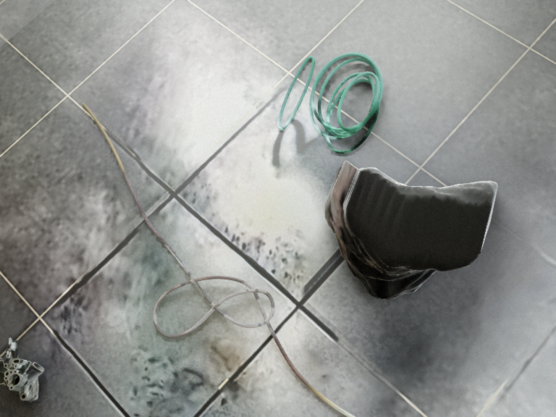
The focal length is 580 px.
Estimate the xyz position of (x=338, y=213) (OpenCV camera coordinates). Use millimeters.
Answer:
(129, 12, 1242)

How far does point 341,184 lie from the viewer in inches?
50.80

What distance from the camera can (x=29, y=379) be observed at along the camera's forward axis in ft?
4.070

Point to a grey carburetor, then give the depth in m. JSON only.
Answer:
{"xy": [22, 373], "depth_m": 1.241}

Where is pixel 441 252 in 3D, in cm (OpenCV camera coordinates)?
(29.0, 7.8, 103.4)

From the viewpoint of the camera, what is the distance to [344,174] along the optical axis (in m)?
1.316

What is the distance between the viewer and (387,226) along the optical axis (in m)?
1.072

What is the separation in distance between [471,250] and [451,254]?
1.67 inches

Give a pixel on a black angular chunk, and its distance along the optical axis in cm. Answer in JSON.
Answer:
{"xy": [392, 213], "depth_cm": 109.4}

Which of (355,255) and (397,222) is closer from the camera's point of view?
(397,222)

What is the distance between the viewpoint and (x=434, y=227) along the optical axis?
1068 mm

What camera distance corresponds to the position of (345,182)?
4.250ft

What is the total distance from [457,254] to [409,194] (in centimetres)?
15.8

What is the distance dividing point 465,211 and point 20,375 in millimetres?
966

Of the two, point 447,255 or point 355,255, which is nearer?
point 447,255

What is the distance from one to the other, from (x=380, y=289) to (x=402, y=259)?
6.56 inches

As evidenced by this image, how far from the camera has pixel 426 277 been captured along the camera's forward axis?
120.4 centimetres

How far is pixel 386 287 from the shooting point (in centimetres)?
116.8

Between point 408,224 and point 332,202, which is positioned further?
point 332,202
